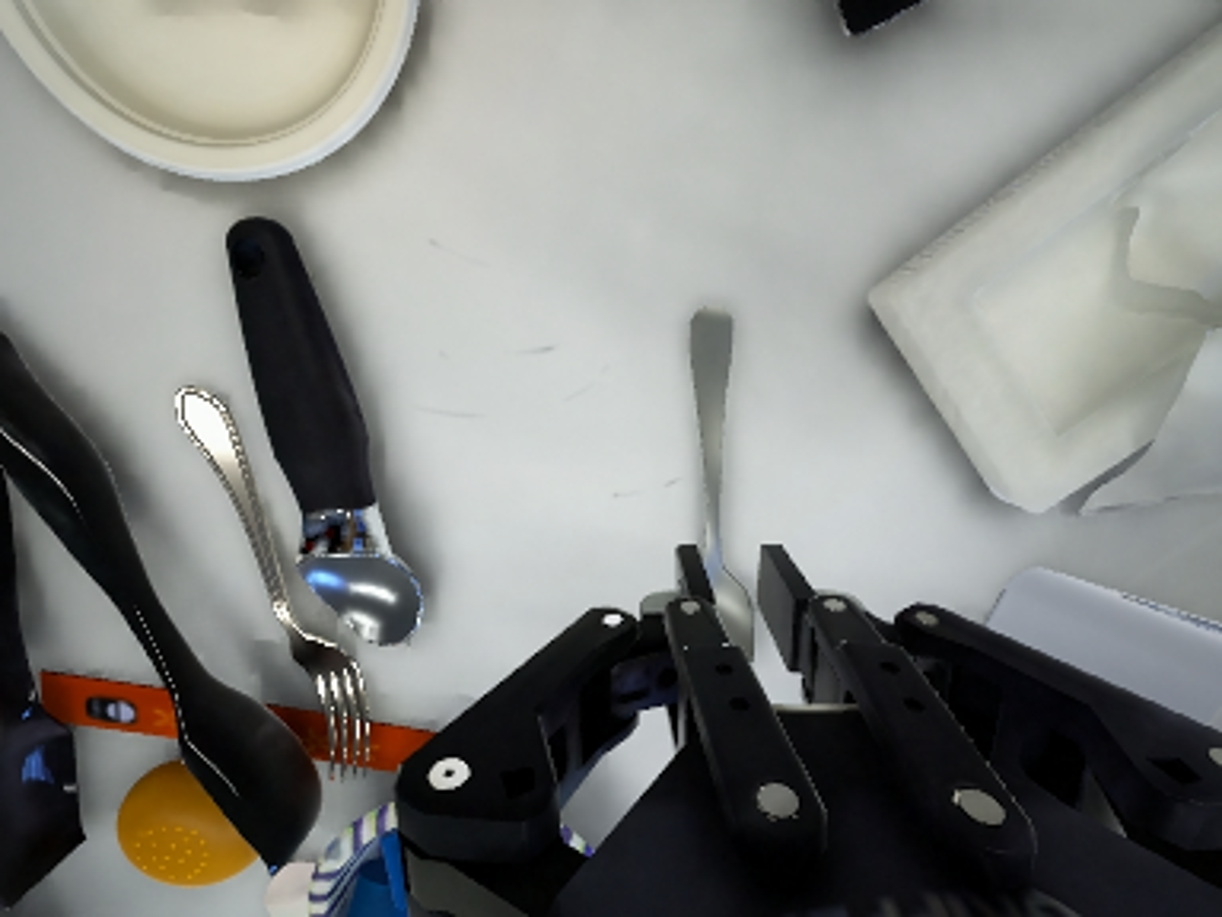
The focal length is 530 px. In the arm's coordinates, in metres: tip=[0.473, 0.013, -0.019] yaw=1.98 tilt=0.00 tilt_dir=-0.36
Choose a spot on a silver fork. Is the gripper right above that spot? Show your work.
Silver fork: pixel (192, 402)
Spot straight below the gripper: (697, 498)
Error right in the picture ≈ -0.216 m
Error up in the picture ≈ 0.045 m
Picture right, in the arm's axes = (cos(yaw), sin(yaw)) = (cos(1.98), sin(1.98)) = (-0.398, 0.917)
Picture up, in the arm's axes = (-sin(yaw), cos(yaw)) = (-0.917, -0.398)
Move = error right × picture right + error up × picture up = -0.216 × (-0.398, 0.917) + 0.045 × (-0.917, -0.398) = (0.045, -0.216) m
Goal = tip + move = (0.473, 0.013) + (0.045, -0.216) = (0.518, -0.203) m
Distance to move = √(0.045² + (-0.216)²) = 0.221 m
Lined up (within 0.02 m)? 0.221 ≥ 0.02, so no
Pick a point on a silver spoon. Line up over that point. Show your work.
Silver spoon: pixel (714, 329)
Spot straight below the gripper: (697, 498)
Error right in the picture ≈ 0.004 m
Error up in the picture ≈ 0.075 m
Picture right, in the arm's axes = (cos(yaw), sin(yaw)) = (cos(1.98), sin(1.98)) = (-0.398, 0.917)
Picture up, in the arm's axes = (-sin(yaw), cos(yaw)) = (-0.917, -0.398)
Move = error right × picture right + error up × picture up = 0.004 × (-0.398, 0.917) + 0.075 × (-0.917, -0.398) = (-0.070, -0.026) m
Goal = tip + move = (0.473, 0.013) + (-0.070, -0.026) = (0.403, -0.013) m
Distance to move = √((-0.070)² + (-0.026)²) = 0.075 m
Lined up to begin with (within 0.02 m)? 0.075 ≥ 0.02, so no
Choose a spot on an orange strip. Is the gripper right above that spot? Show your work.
Orange strip: pixel (58, 686)
Spot straight below the gripper: (697, 498)
Error right in the picture ≈ -0.310 m
Error up in the picture ≈ -0.093 m
Picture right, in the arm's axes = (cos(yaw), sin(yaw)) = (cos(1.98), sin(1.98)) = (-0.398, 0.917)
Picture up, in the arm's axes = (-sin(yaw), cos(yaw)) = (-0.917, -0.398)
Move = error right × picture right + error up × picture up = -0.310 × (-0.398, 0.917) + (-0.093) × (-0.917, -0.398) = (0.209, -0.247) m
Goal = tip + move = (0.473, 0.013) + (0.209, -0.247) = (0.682, -0.234) m
Distance to move = √(0.209² + (-0.247)²) = 0.324 m
Lined up (within 0.02 m)? 0.324 ≥ 0.02, so no
